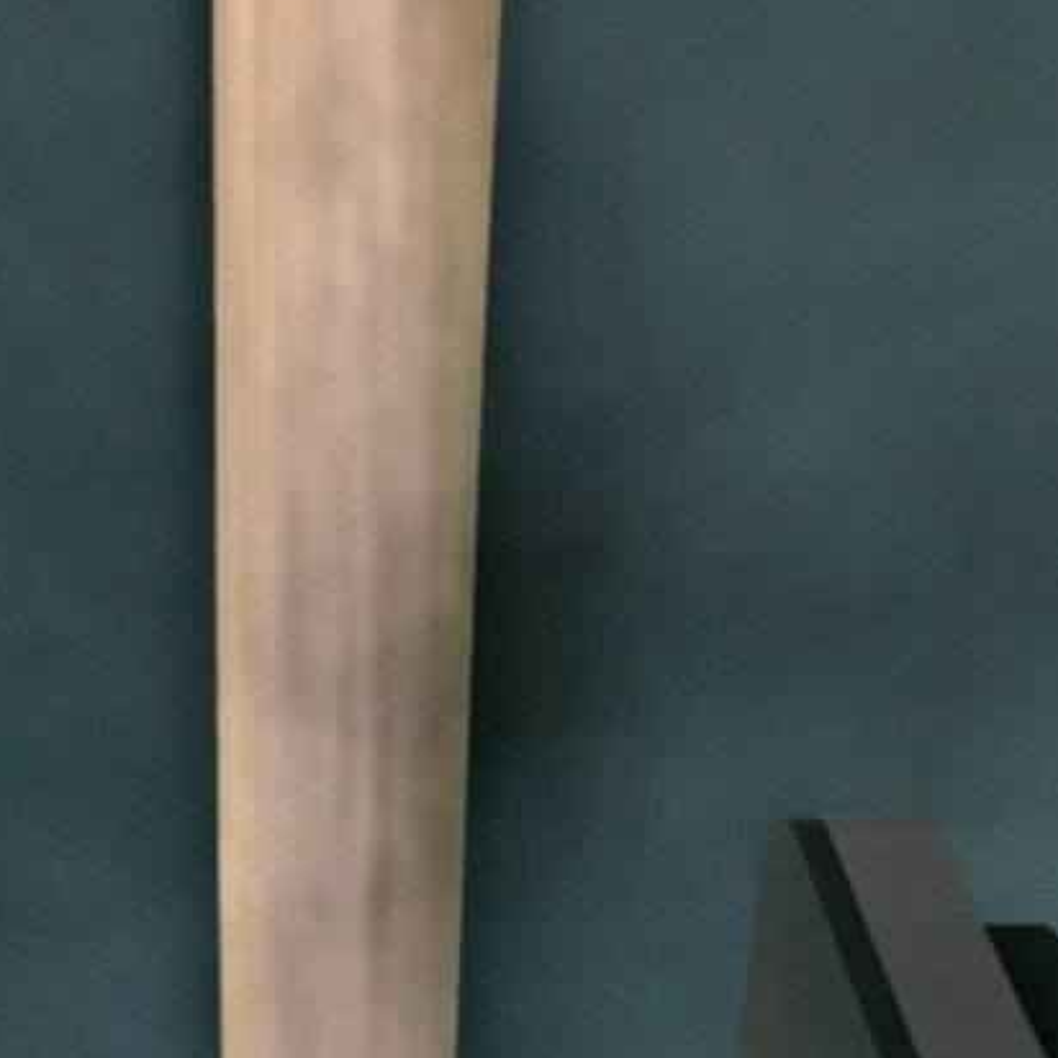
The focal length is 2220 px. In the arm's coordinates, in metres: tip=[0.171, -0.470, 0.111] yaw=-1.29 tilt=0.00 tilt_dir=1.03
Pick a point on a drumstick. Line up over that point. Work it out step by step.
Drumstick: at (355, 62)
Spot straight below the gripper: (327, 753)
Error right in the image ≈ 0.001 m
Error up in the image ≈ 0.040 m
Image right, in the arm's axes = (cos(yaw), sin(yaw)) = (cos(-1.29), sin(-1.29)) = (0.277, -0.961)
Image up, in the arm's axes = (-sin(yaw), cos(yaw)) = (0.961, 0.277)
Move = error right * image right + error up * image up = 0.001 * (0.277, -0.961) + 0.040 * (0.961, 0.277) = (0.039, 0.010) m
Target = tip + move = (0.171, -0.470) + (0.039, 0.010) = (0.210, -0.460) m
Length of the move = sqrt(0.039^2 + 0.010^2) = 0.040 m
Already lined up (within 0.02 m)? 0.040 >= 0.02, so no
